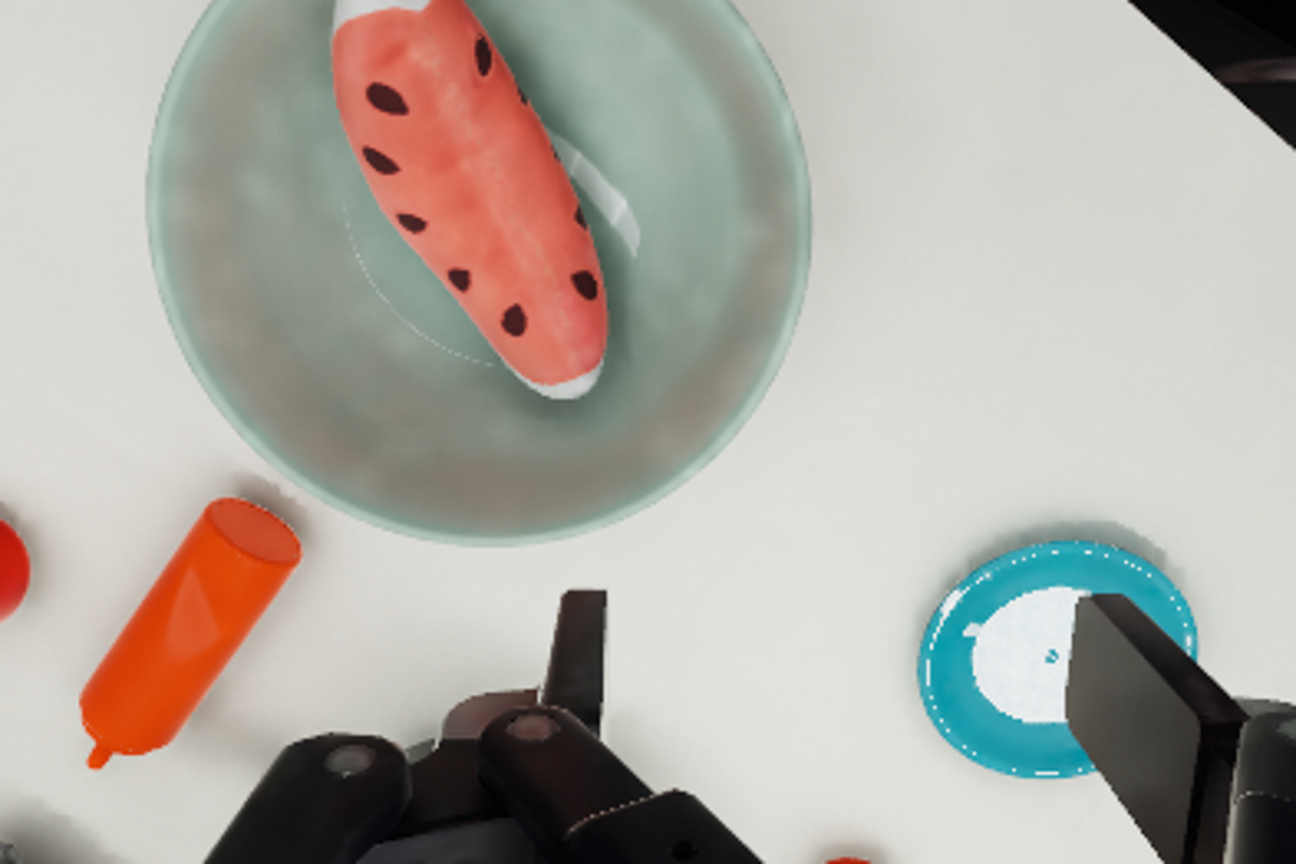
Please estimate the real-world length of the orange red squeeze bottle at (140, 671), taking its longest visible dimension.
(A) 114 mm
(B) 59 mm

A

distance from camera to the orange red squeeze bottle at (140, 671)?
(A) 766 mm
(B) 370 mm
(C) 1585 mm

B

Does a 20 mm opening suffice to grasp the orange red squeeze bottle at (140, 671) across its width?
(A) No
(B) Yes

A

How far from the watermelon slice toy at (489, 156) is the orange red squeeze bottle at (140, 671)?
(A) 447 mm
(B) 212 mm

B

